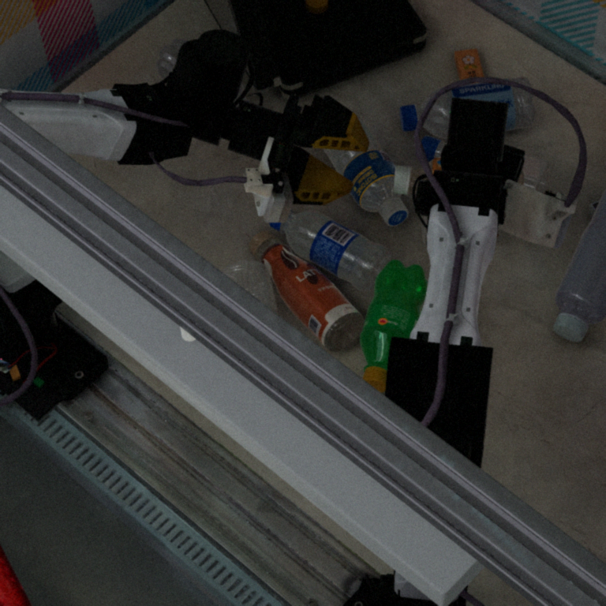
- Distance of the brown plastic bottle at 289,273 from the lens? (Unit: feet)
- 7.0 ft
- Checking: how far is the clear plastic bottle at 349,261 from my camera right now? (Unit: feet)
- 7.1 ft
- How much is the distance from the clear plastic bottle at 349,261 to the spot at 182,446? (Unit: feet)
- 1.0 ft
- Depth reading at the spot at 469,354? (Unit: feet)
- 5.2 ft
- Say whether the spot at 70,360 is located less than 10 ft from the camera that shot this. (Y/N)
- Y
